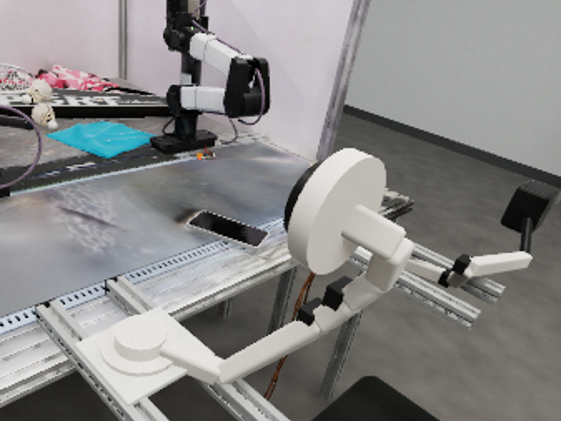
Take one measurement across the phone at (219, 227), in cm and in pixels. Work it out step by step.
Physical size ≈ 15.8 cm
Endpoints: (191, 218), (264, 242)
Apparent size = √((264 − 191)² + (242 − 218)²) = 77 px
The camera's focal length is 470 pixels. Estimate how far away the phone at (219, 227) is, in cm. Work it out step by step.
Depth = focal length × physical size / apparent size = 470 × 15.8 / 77 = 96.4 cm
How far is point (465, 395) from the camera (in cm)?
171.2
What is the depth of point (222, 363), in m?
0.558
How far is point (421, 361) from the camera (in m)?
1.835
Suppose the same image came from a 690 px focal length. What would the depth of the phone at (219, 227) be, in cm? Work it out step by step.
Depth = focal length × physical size / apparent size = 690 × 15.8 / 77 = 141.6 cm
